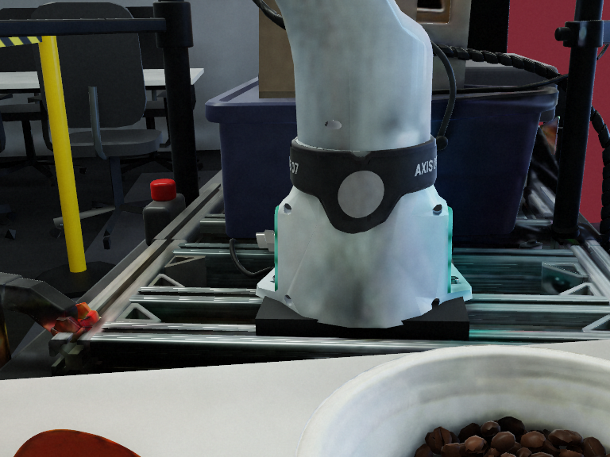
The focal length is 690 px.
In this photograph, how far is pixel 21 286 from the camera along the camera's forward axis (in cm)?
59.7

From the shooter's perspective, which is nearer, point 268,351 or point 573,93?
point 268,351

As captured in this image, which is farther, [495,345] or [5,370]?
[5,370]

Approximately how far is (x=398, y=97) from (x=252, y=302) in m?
0.230

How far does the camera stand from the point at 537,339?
21.22 inches

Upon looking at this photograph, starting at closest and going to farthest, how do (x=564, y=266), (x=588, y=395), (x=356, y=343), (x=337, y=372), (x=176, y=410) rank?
(x=588, y=395) < (x=176, y=410) < (x=337, y=372) < (x=356, y=343) < (x=564, y=266)

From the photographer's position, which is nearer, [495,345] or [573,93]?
[495,345]

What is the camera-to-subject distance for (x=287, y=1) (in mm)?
497

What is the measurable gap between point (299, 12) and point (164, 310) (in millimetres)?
293

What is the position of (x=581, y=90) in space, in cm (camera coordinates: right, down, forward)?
(29.9, -15.0, 73.0)

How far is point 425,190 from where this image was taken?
54.9cm

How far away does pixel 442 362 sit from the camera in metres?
0.277

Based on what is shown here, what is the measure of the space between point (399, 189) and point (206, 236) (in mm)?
406

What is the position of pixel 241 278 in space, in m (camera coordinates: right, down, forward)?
(-0.069, 0.054, 0.751)

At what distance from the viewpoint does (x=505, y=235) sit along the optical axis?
2.692 feet

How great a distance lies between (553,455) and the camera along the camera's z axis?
262 mm

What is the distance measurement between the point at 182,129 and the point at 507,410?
30.54 inches

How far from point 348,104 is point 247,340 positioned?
0.200 m

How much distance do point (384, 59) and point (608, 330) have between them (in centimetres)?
28.7

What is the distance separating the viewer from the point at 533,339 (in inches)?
21.23

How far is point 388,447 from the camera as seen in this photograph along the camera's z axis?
260mm

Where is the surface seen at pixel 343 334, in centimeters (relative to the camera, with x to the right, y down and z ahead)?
(3.1, 8.5, 55.5)

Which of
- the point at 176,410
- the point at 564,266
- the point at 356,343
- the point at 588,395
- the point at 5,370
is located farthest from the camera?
the point at 564,266
